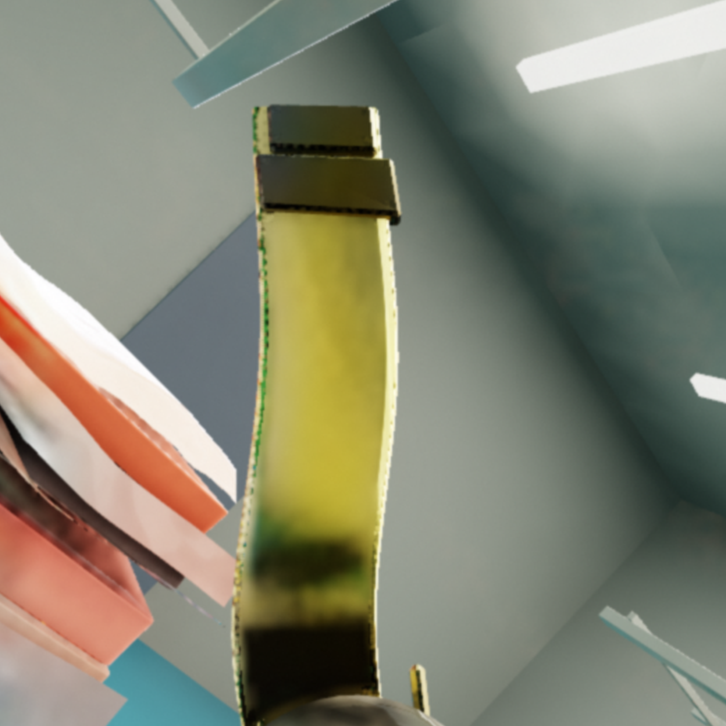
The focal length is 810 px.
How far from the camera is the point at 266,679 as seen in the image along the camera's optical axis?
0.10 meters

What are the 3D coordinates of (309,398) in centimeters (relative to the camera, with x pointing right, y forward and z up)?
(-0.7, 11.3, -0.5)

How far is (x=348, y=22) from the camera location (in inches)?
38.43

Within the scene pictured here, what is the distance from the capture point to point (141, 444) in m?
0.42

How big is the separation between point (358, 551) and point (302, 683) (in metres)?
0.02

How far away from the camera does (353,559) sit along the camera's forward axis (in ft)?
0.34

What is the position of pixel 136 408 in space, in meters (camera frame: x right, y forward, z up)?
(-0.117, 0.424, -0.025)

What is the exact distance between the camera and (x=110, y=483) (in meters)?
0.40

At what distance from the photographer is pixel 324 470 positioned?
10.9 centimetres

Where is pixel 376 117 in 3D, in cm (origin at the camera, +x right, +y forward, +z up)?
(0.2, 13.5, 3.7)

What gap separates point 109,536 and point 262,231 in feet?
1.07

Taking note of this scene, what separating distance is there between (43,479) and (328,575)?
32.4 cm

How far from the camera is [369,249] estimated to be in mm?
124

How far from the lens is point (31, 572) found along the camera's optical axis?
1.295 ft

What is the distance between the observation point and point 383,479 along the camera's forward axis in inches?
4.29
